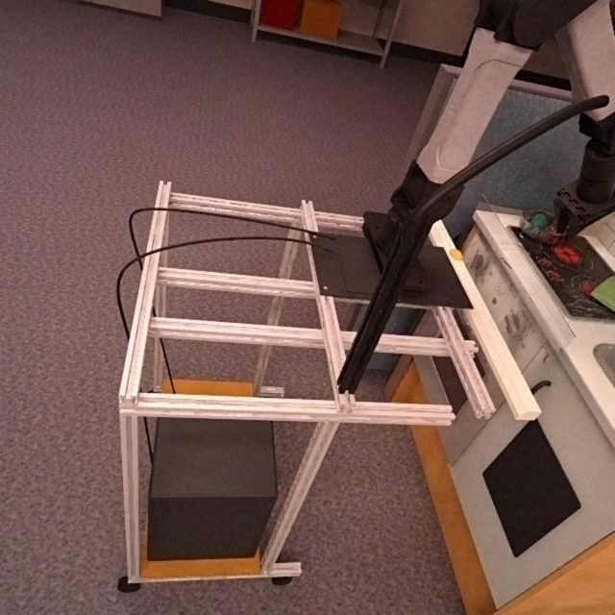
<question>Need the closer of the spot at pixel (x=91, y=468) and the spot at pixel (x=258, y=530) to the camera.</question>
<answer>Looks like the spot at pixel (x=258, y=530).</answer>
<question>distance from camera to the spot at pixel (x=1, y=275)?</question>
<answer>Maybe 4.9 ft.</answer>
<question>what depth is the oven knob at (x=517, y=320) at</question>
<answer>The camera is 3.0 ft from the oven knob at (x=517, y=320).</answer>
